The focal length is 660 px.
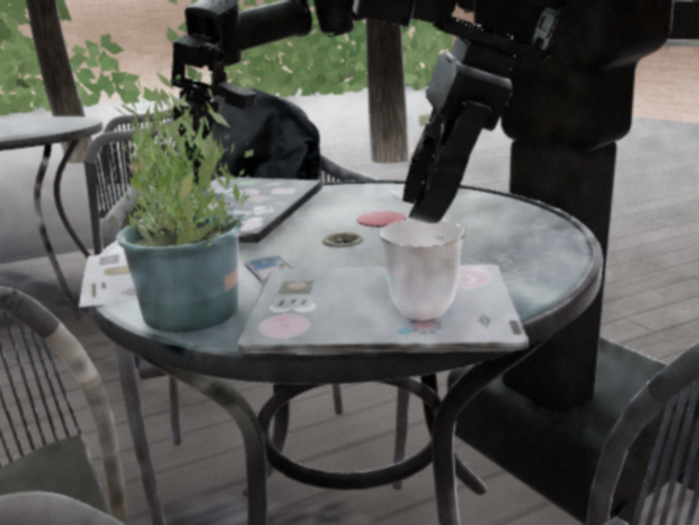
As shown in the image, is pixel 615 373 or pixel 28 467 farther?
pixel 615 373

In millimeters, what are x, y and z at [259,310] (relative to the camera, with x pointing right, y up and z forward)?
(-107, -56, 771)

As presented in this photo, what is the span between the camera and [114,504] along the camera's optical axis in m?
1.192

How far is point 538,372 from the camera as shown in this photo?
1.430 meters

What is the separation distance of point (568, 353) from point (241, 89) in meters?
0.853

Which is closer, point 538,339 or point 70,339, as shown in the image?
point 538,339

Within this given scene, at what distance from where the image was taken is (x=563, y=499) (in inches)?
54.56

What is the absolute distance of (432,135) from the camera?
0.655 m

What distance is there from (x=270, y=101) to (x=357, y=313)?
0.954 meters

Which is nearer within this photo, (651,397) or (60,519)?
(60,519)

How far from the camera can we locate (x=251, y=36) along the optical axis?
133.7 cm

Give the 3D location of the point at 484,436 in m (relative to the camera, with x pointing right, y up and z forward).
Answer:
(0.319, -0.412, 1.559)

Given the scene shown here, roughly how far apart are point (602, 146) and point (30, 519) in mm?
1125

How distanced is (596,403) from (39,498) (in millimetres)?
1217

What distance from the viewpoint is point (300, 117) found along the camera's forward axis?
1592 millimetres

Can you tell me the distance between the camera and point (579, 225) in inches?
41.76

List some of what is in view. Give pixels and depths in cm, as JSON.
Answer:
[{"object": "chair", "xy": [70, 471], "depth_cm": 101.6}, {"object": "green plant", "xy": [173, 285], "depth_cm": 74.4}, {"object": "white mug", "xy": [408, 264], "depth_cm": 68.9}, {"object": "gray laptop", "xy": [348, 295], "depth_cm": 79.6}]

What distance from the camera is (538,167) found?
1298 millimetres
